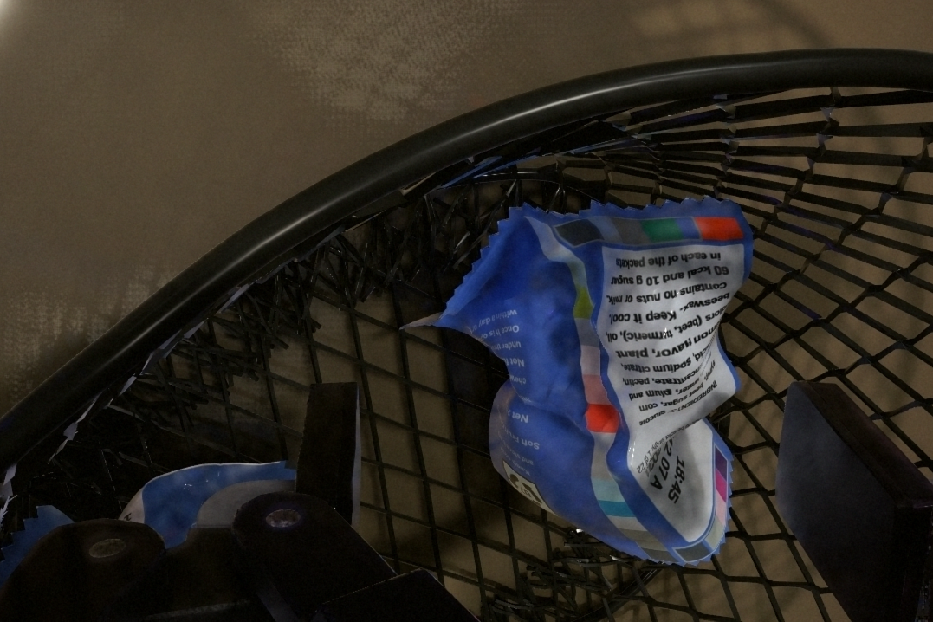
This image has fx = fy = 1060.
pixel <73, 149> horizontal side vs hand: left
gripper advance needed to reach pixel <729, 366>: 10 mm
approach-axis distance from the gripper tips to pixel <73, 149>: 25 mm
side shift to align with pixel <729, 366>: 30 mm right
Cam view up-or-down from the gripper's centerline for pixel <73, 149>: up
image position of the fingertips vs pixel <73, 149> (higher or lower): lower
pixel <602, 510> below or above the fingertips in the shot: below
